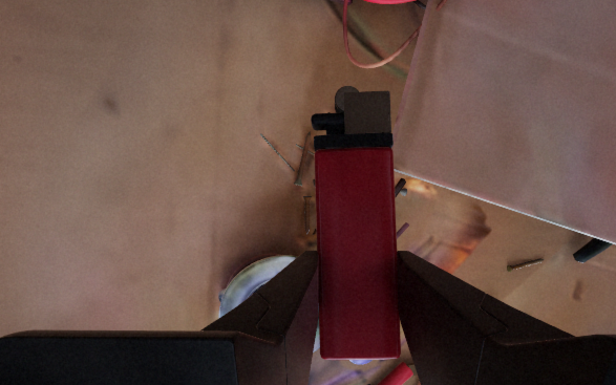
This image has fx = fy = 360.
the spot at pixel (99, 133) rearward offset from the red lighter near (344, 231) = 0.106 m.
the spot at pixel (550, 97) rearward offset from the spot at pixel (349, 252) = 0.095 m.
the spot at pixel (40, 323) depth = 0.208 m.
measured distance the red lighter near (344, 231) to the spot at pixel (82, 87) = 0.182 m.
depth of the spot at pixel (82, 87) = 0.204 m.
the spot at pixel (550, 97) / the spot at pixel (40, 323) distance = 0.318 m.
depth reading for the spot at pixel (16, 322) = 0.205 m.
